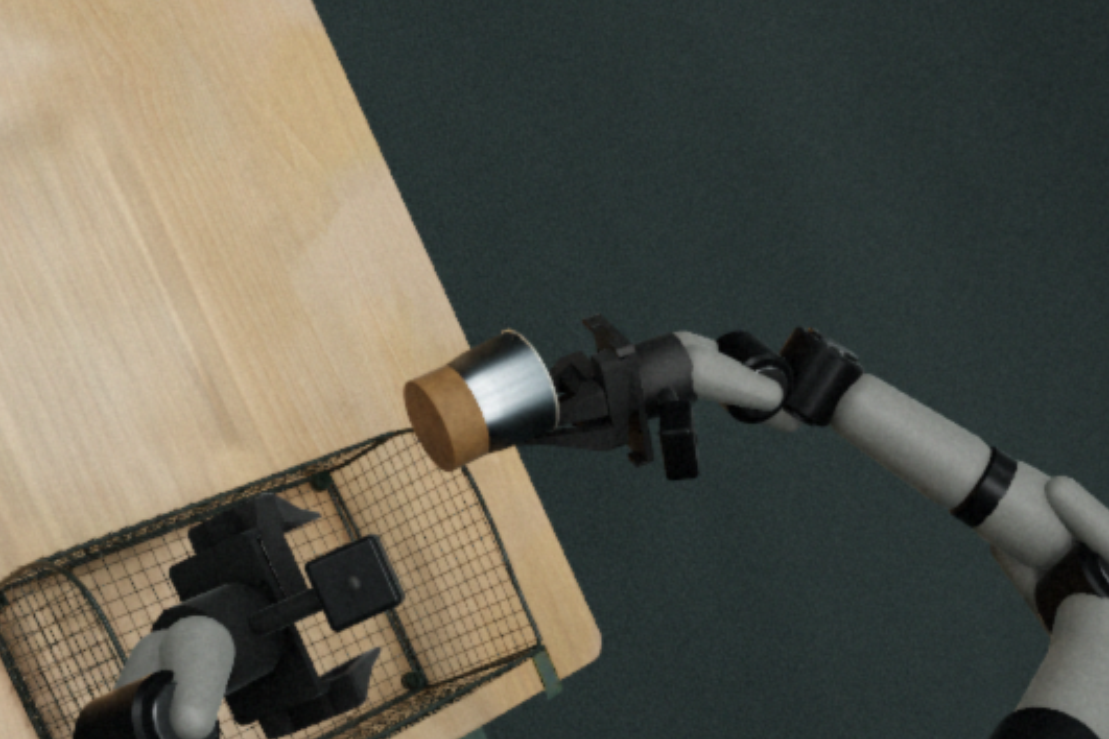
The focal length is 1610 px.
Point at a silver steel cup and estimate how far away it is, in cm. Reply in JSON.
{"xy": [521, 395], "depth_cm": 110.3}
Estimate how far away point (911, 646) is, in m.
2.761
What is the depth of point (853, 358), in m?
1.241
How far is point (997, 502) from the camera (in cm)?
124.3
